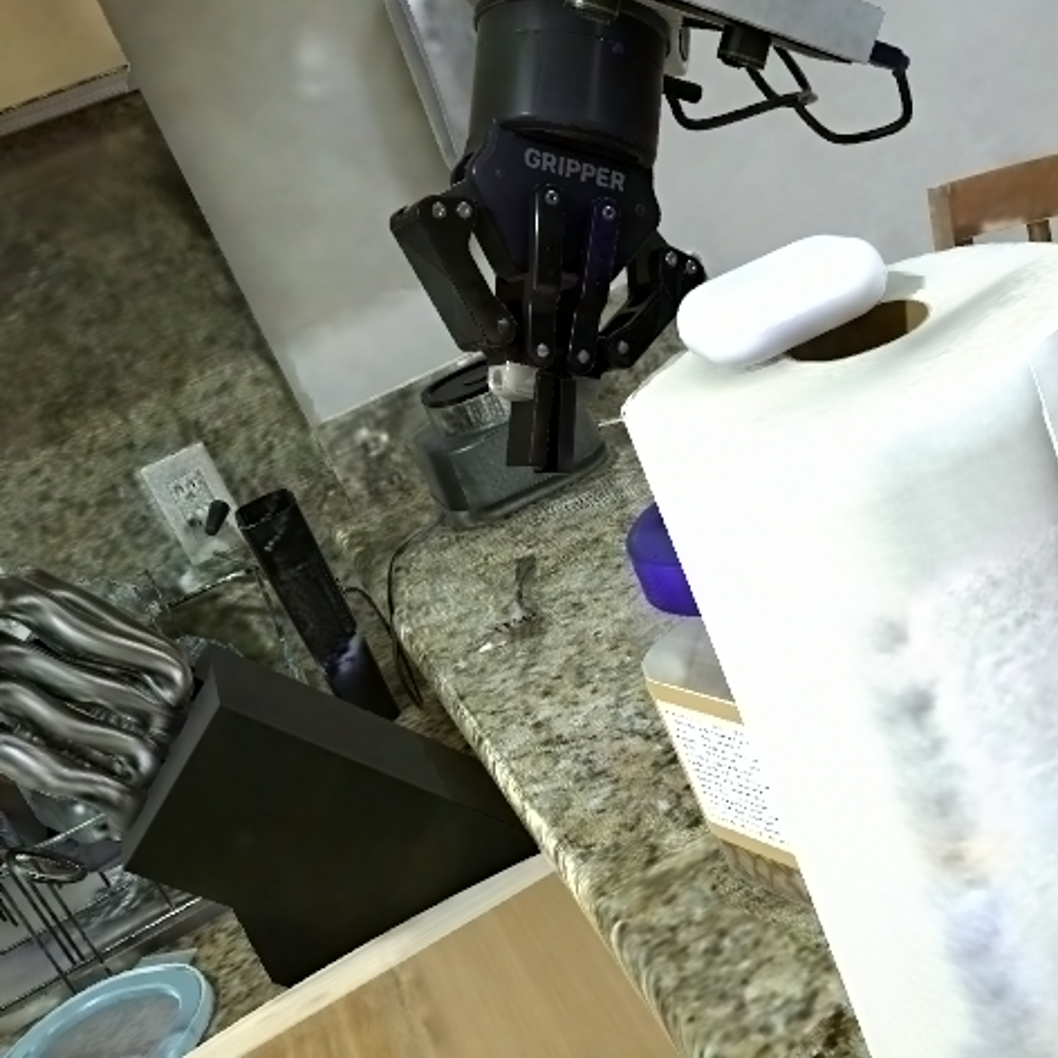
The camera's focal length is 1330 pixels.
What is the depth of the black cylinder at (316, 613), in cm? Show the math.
Physical span ~ 4.9 cm
Opposite edges: (293, 625), (344, 599)
Span in pixels = sqrt((344 - 293)**2 + (625 - 599)**2) = 57 px
Depth = focal length * physical span / span in pixels = 1330 * 4.9 / 57 = 114.3 cm
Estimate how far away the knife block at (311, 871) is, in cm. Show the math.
Physical span ~ 18.3 cm
Opposite edges: (266, 975), (379, 717)
Span in pixels = sqrt((379 - 266)**2 + (975 - 717)**2) = 282 px
Depth = focal length * physical span / span in pixels = 1330 * 18.3 / 282 = 86.3 cm
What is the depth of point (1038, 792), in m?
0.358
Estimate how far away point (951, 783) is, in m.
0.354
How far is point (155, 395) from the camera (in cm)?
131.7
